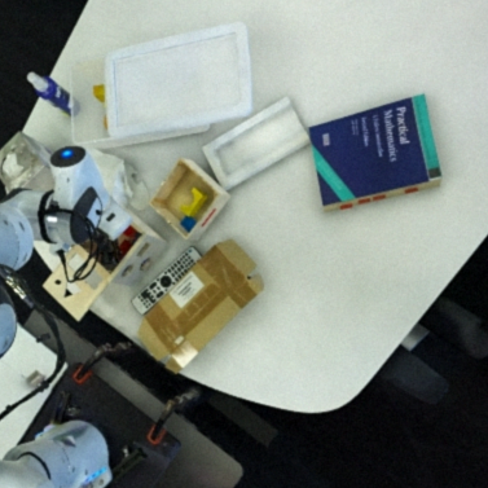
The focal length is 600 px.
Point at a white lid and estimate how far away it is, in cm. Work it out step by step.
Position in the image: (241, 148)
Edge pixels: (212, 169), (298, 119)
Size in the image = sqrt((298 - 212)^2 + (169 - 119)^2) = 99 px
Real size ≈ 22.0 cm
Distance from the camera = focal length * real size / size in the image = 600 * 22.0 / 99 = 133.3 cm
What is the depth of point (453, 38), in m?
1.249
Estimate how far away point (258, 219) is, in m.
1.372
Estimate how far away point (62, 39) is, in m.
2.389
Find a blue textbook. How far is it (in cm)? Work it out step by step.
Position in the image: (363, 140)
Edge pixels: (316, 167), (433, 139)
Size in the image = sqrt((433 - 316)^2 + (167 - 139)^2) = 120 px
Real size ≈ 23.8 cm
Distance from the camera = focal length * real size / size in the image = 600 * 23.8 / 120 = 119.0 cm
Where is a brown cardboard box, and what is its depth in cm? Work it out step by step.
Position in the image: (207, 300)
Edge pixels: (150, 352), (249, 257)
Size in the image = sqrt((249 - 150)^2 + (352 - 257)^2) = 137 px
Real size ≈ 31.5 cm
Distance from the camera = focal length * real size / size in the image = 600 * 31.5 / 137 = 138.0 cm
